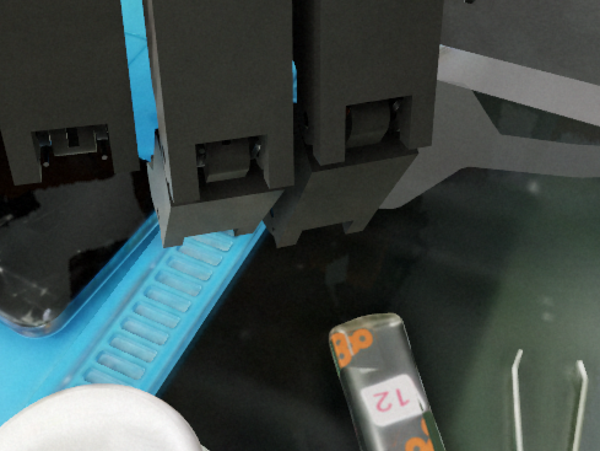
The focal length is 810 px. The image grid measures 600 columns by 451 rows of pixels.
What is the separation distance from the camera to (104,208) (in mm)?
268

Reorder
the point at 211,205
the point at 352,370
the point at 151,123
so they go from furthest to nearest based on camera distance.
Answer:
the point at 151,123 → the point at 352,370 → the point at 211,205

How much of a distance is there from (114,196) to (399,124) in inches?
5.11

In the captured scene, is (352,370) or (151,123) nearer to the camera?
(352,370)

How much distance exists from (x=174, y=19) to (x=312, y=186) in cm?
5.4

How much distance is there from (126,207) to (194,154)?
0.386 ft

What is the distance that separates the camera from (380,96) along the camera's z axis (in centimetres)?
16.1

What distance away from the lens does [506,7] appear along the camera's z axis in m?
0.847

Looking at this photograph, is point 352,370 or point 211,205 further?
point 352,370

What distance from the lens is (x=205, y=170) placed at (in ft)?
0.557

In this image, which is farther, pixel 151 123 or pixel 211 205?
pixel 151 123

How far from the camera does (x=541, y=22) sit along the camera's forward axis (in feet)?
2.722

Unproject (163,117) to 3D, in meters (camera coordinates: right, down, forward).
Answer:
(-0.025, -0.020, 0.152)

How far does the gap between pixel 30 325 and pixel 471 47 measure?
2.150ft

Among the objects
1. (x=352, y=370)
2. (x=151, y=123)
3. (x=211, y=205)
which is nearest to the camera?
(x=211, y=205)

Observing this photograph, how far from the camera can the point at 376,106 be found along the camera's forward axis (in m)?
0.167

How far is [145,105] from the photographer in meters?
0.312

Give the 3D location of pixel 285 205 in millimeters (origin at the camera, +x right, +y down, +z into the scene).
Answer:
(-4, -5, 201)

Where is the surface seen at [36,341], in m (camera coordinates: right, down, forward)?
(-0.080, 0.035, 0.247)

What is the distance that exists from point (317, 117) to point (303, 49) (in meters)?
0.014

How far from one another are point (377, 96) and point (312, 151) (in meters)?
0.021

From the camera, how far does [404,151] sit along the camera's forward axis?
0.178 metres

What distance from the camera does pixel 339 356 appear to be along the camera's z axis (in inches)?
9.15
